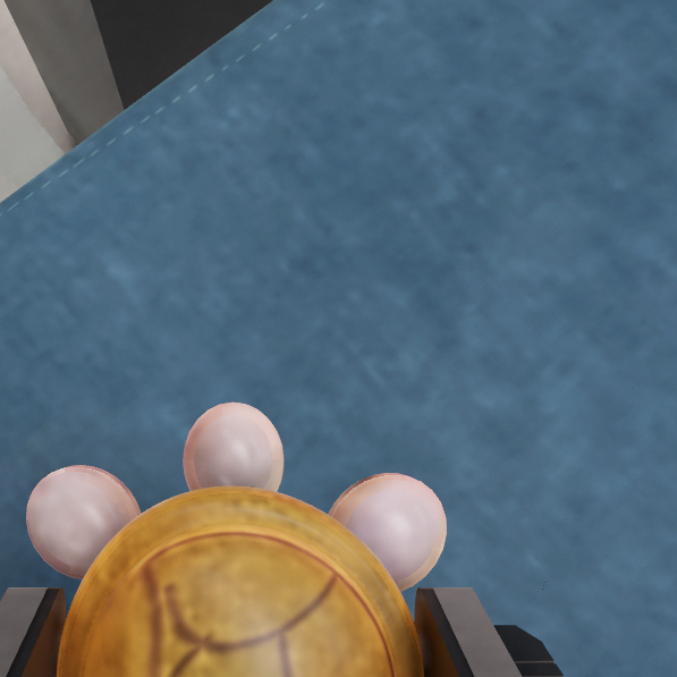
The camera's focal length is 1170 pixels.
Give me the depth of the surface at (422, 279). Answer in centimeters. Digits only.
24.8

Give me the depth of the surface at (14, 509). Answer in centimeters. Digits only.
23.5

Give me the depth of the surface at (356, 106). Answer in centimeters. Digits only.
25.1

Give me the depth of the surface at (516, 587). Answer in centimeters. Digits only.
24.1

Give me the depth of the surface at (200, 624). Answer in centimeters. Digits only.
13.4

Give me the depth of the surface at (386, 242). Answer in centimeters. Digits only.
24.8

